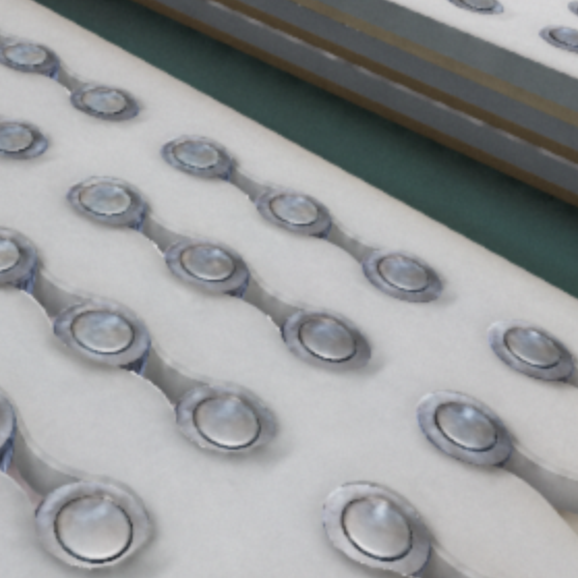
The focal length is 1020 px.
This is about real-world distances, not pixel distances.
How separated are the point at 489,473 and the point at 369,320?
0.027 meters

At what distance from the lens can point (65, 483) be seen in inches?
4.21

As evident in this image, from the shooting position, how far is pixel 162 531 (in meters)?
0.103

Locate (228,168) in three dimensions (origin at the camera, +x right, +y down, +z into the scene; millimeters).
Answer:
(-10, -19, 163)

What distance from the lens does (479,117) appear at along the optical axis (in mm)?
209

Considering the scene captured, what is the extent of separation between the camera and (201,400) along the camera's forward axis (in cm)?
12.0

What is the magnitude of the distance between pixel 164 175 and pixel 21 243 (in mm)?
31

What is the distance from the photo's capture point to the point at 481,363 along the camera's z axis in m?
0.141

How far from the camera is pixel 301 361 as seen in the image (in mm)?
130

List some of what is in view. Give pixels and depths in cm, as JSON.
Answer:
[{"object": "silvery-grey round disc", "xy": [245, 419], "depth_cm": 11.9}]

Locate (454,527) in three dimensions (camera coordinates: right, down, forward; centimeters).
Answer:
(1.8, 2.6, 11.6)

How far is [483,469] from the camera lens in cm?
12.4

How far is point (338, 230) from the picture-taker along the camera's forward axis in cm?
15.9
